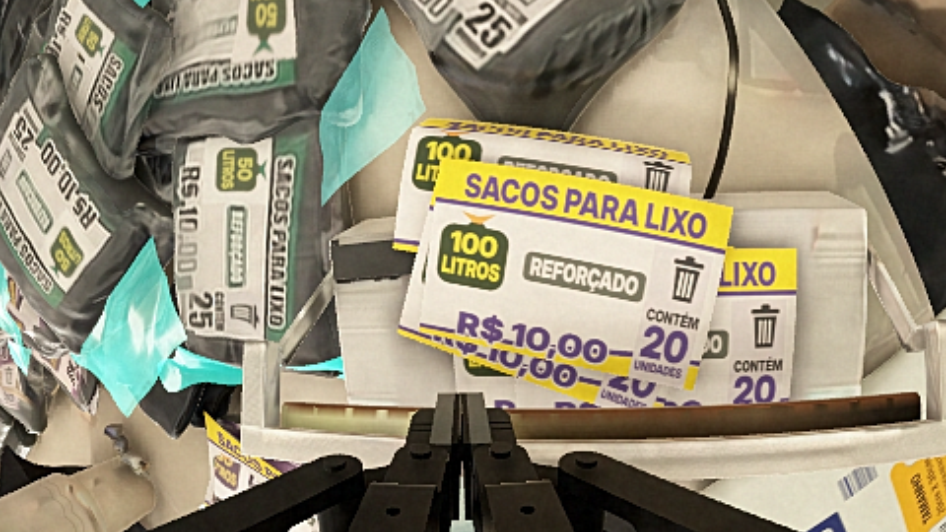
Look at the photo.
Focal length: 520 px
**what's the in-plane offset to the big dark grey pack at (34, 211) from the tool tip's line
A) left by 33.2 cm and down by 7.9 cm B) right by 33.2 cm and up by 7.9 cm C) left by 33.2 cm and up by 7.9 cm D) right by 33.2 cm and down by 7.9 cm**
C

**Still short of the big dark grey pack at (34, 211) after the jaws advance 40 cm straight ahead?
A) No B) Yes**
A

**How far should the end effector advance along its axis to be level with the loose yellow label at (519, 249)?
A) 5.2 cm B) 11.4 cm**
B

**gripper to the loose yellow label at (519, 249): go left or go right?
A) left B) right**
B

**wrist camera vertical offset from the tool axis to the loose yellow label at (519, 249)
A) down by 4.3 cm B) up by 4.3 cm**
B

